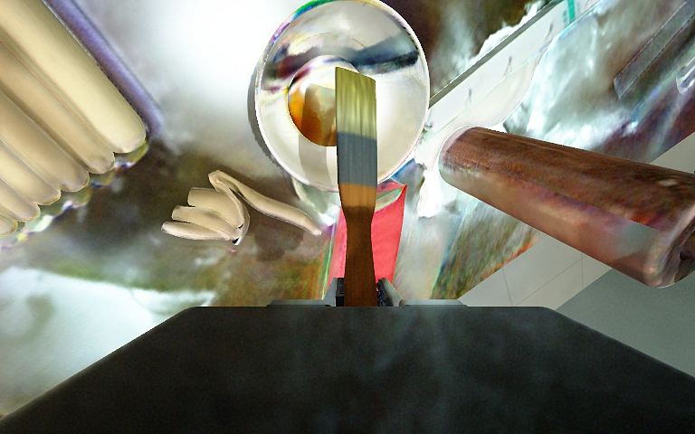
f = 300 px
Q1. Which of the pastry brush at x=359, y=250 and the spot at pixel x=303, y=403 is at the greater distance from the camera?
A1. The pastry brush at x=359, y=250

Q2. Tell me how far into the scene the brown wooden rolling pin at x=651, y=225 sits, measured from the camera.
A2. 191 mm

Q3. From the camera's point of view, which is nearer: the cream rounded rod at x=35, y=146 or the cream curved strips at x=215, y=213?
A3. The cream rounded rod

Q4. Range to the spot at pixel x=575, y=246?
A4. 247 mm

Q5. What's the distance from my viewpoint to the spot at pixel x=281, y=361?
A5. 69 mm

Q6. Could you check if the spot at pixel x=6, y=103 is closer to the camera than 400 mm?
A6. Yes

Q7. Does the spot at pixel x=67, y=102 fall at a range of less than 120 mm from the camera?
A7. No

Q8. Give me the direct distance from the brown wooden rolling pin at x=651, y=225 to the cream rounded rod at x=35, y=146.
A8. 434 mm

